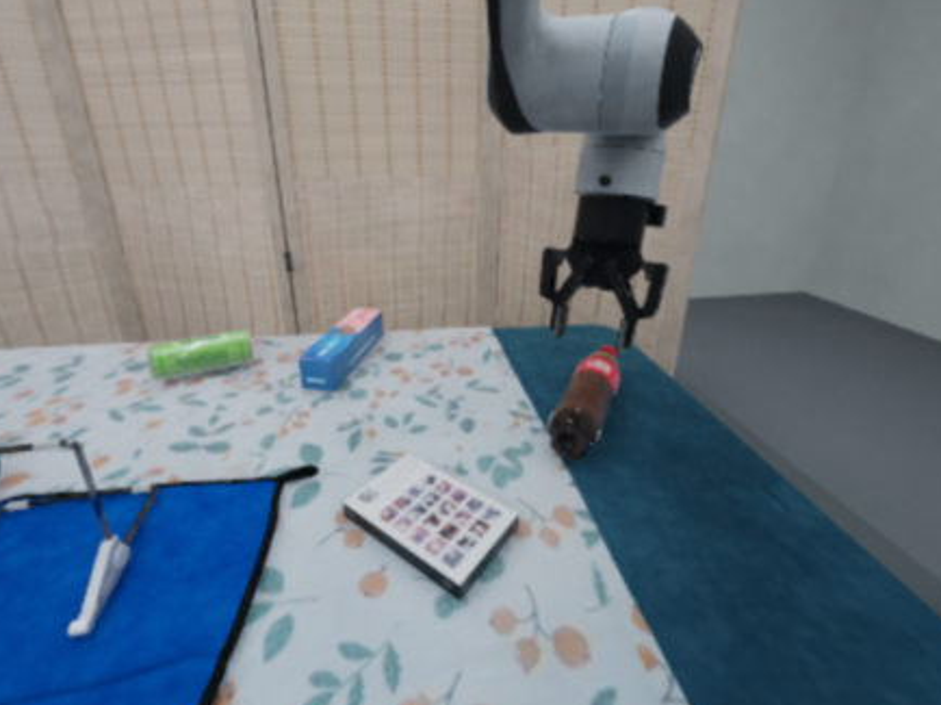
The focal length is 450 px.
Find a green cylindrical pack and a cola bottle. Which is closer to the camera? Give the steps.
Green cylindrical pack: pixel (196, 350), depth ≈ 69.0 cm
Cola bottle: pixel (564, 437), depth ≈ 51.7 cm
Depths: 51.7 < 69.0
Answer: cola bottle
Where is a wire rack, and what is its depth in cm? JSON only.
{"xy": [120, 556], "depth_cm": 37.7}
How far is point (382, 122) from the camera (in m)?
0.95
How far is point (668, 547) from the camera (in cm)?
41.3
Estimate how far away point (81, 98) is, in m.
0.97
